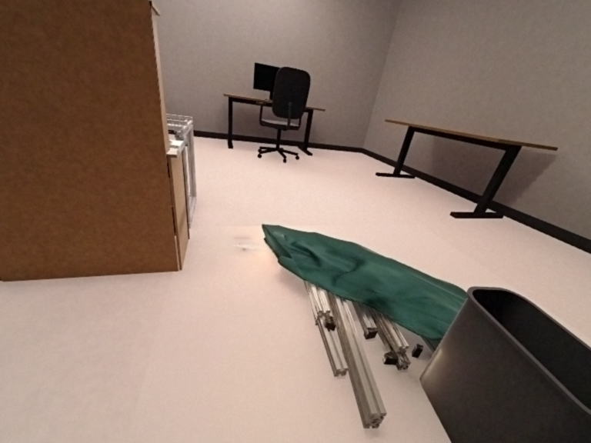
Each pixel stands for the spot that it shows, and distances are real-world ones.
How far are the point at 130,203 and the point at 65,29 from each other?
0.514m

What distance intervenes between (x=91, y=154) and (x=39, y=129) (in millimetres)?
133

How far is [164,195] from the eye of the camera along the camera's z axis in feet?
2.952

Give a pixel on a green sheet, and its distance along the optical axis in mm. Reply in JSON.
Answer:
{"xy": [395, 299], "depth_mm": 934}

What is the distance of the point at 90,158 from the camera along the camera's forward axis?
0.780 metres

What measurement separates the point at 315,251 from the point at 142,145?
2.682 ft

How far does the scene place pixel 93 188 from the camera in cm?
82.5

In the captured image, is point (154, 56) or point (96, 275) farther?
point (96, 275)

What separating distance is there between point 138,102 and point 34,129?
31.1 centimetres

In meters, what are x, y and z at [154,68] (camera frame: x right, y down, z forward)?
(-0.432, -0.470, 0.716)

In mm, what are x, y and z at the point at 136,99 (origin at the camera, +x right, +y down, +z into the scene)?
(-502, -386, 740)

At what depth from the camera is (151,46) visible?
691 millimetres

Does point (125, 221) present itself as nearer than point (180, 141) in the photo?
Yes

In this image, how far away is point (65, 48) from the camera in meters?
0.646

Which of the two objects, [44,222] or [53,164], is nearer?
[53,164]

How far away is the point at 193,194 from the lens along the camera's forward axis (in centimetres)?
173.2

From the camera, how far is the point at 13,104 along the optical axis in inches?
26.41

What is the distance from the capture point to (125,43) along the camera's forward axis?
67.4 cm
